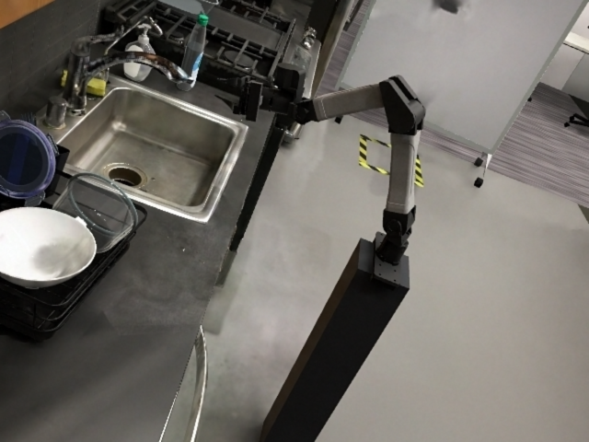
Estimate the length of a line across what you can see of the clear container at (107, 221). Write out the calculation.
True size: about 8.7 cm
Opposite edges: (82, 223), (118, 187)
Apparent size = sqrt((118 - 82)^2 + (223 - 187)^2) = 51 px
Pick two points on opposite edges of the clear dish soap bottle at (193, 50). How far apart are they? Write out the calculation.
True size: about 20.3 cm
Opposite edges: (184, 90), (200, 24)
Apparent size = sqrt((200 - 184)^2 + (90 - 24)^2) = 68 px
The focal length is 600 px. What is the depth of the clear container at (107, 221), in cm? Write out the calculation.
Depth = focal length * true size / apparent size = 600 * 8.7 / 51 = 102.4 cm
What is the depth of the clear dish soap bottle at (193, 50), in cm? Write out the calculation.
Depth = focal length * true size / apparent size = 600 * 20.3 / 68 = 179.1 cm
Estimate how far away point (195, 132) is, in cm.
179.0
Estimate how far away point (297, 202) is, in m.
3.26
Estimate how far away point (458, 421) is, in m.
2.37
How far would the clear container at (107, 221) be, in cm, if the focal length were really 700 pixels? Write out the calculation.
Depth = focal length * true size / apparent size = 700 * 8.7 / 51 = 119.4 cm
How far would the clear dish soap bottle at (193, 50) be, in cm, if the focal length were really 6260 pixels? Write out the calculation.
Depth = focal length * true size / apparent size = 6260 * 20.3 / 68 = 1868.8 cm
